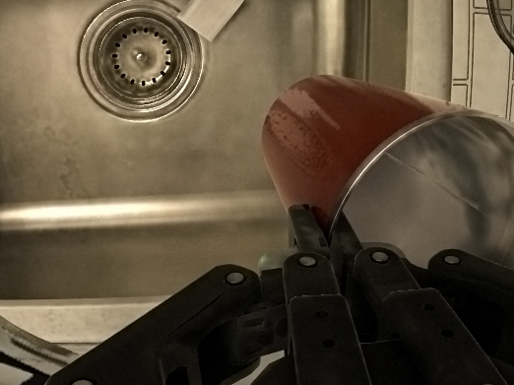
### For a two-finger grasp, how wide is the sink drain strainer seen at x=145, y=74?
7.9cm

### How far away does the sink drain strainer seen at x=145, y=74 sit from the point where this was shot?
49.1cm

